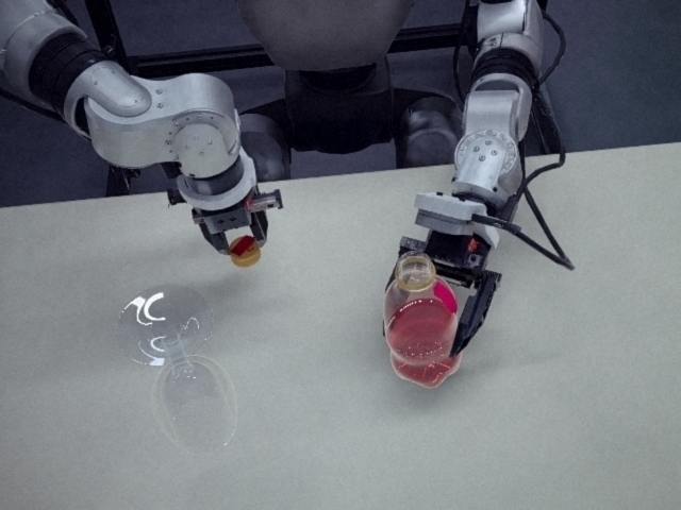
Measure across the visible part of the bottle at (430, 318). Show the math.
True span ≈ 5.9 cm
Endpoints: (384, 322), (456, 316)
Span in the image = √((456 - 384)² + (322 - 316)²) = 72 px
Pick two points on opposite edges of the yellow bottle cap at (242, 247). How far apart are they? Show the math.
True span ≈ 3.0 cm
Endpoints: (239, 237), (249, 266)
Span in the image = √((249 - 239)² + (266 - 237)²) = 31 px
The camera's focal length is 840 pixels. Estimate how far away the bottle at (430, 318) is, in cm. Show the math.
Depth = focal length × true span / span in the image = 840 × 5.9 / 72 = 68.8 cm
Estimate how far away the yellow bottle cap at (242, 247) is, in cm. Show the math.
Depth = focal length × true span / span in the image = 840 × 3.0 / 31 = 81.3 cm
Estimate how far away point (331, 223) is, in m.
0.869
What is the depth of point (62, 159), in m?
1.976
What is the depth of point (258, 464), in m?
0.720
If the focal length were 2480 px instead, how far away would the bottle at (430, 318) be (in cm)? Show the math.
Depth = focal length × true span / span in the image = 2480 × 5.9 / 72 = 203.2 cm
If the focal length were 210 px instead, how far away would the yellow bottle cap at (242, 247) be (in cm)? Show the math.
Depth = focal length × true span / span in the image = 210 × 3.0 / 31 = 20.3 cm
